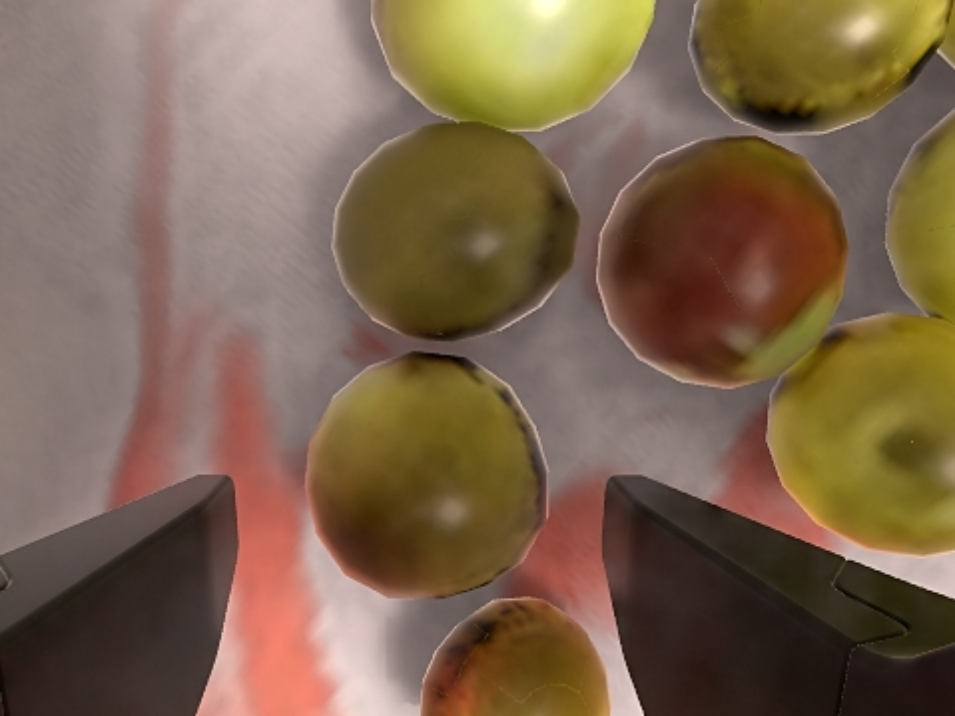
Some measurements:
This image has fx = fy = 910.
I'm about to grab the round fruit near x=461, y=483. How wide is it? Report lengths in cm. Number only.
3.0
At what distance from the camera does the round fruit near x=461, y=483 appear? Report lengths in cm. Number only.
10.6
